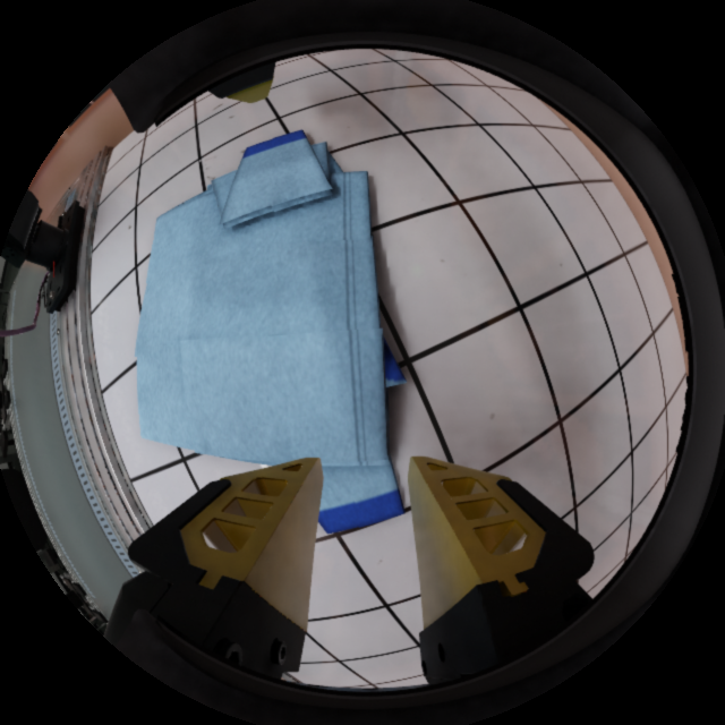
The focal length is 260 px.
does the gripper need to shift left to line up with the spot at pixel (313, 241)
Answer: Yes.
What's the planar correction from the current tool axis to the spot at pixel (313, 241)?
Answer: 1.5 inches left, 3.3 inches up.
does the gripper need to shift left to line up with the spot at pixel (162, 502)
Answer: Yes.
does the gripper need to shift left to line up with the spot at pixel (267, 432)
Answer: Yes.
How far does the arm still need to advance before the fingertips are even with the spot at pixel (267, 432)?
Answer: About 2.2 inches.
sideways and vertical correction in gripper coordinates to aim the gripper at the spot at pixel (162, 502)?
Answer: 7.7 inches left, 4.7 inches down.
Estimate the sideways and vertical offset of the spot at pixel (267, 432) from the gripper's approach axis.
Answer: 2.4 inches left, 1.1 inches down.
